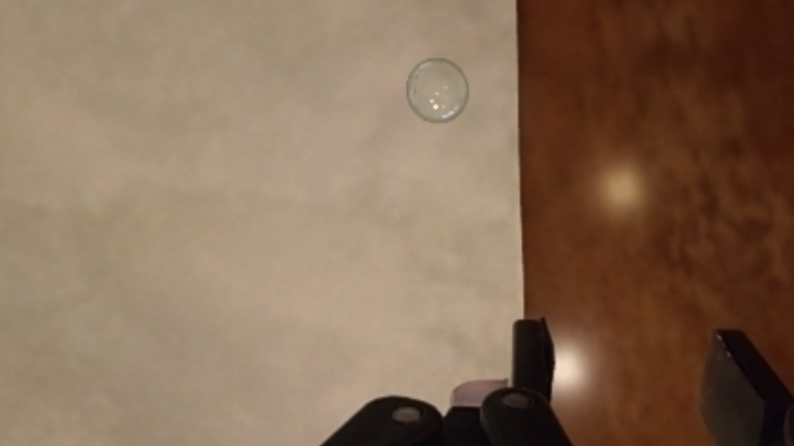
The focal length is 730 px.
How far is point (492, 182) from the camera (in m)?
0.219
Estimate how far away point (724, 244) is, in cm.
22.7
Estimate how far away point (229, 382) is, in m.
0.246
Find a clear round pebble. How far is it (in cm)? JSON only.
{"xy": [426, 89], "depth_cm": 20.3}
